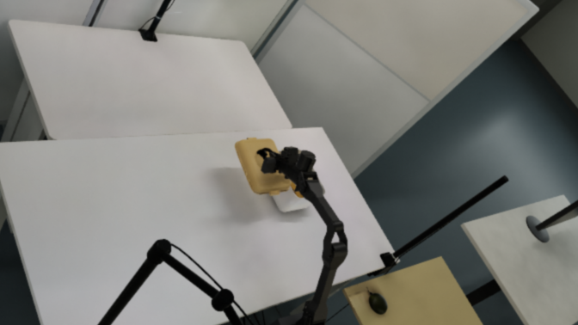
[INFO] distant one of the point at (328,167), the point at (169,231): the point at (328,167)
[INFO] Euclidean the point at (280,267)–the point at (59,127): 3.2 feet
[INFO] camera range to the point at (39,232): 5.7 feet
